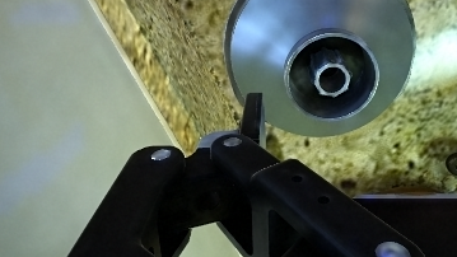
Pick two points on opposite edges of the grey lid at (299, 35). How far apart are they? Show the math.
Physical span ≈ 13.1 cm
Opposite edges: (230, 13), (411, 73)
Span in the image = √((411 − 230)² + (73 − 13)²) = 191 px
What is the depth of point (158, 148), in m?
0.11
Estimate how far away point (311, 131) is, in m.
0.29
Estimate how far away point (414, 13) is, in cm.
40.3
